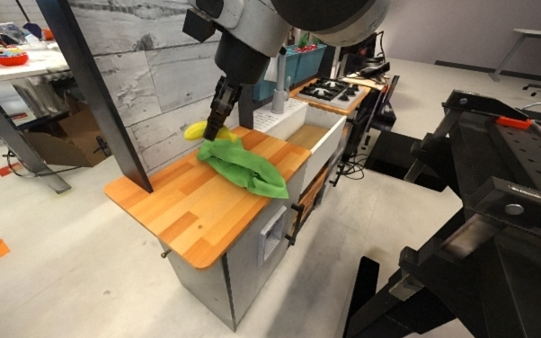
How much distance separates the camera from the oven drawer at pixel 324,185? Approx. 1028 mm
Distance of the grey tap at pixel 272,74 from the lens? Approx. 578 mm
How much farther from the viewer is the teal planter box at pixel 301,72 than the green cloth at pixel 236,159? Approx. 433 mm
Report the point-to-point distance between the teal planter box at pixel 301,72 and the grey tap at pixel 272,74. Approx. 347 mm
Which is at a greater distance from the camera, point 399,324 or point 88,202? Point 88,202
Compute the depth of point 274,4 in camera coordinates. Approx. 179 mm
